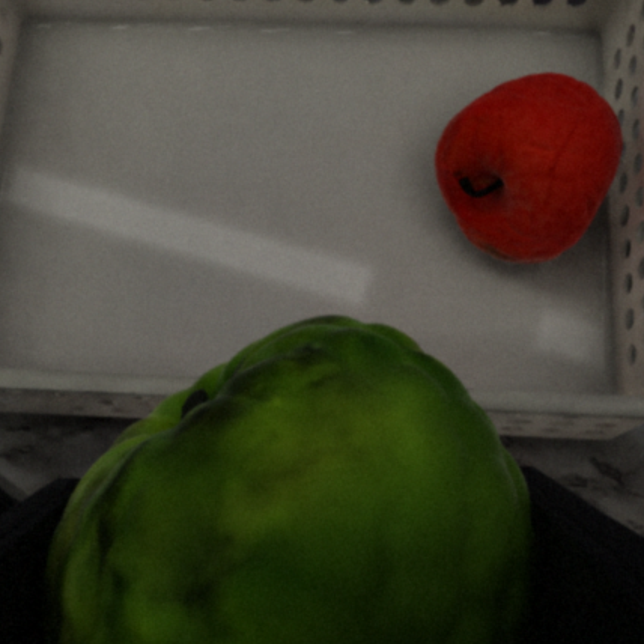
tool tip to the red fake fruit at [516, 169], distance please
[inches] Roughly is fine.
8 in
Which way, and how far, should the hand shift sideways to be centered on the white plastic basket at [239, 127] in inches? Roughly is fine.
left: 1 in
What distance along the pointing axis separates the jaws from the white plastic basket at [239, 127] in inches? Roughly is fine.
10 in
